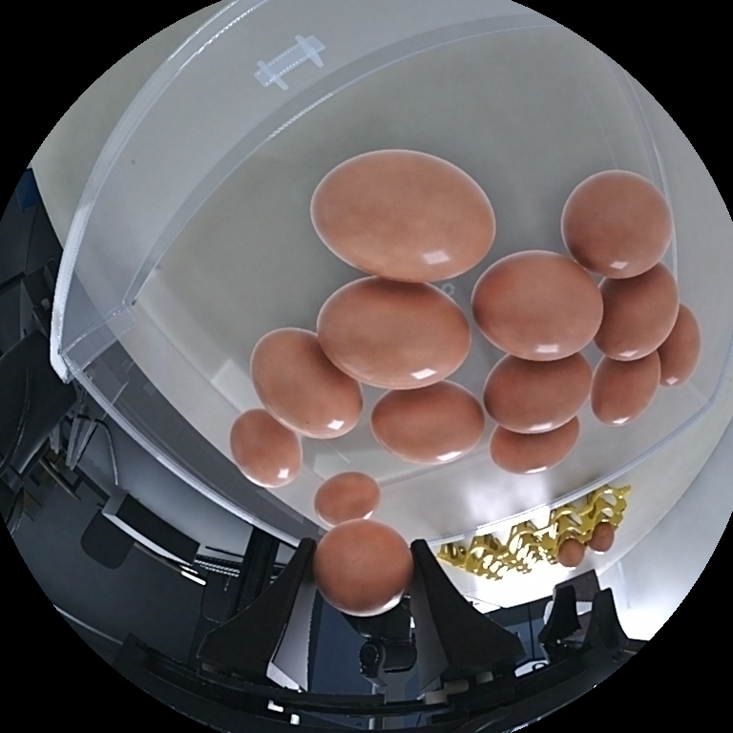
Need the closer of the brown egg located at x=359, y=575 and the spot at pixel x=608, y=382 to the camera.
It looks like the brown egg located at x=359, y=575 is nearer.
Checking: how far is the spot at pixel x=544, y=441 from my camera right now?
Its depth is about 11.5 cm.
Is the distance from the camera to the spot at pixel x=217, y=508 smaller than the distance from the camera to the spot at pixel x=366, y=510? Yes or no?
No
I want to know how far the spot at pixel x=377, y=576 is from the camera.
Maybe 7.1 cm.
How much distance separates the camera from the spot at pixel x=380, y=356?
Somewhere near 8.2 cm.
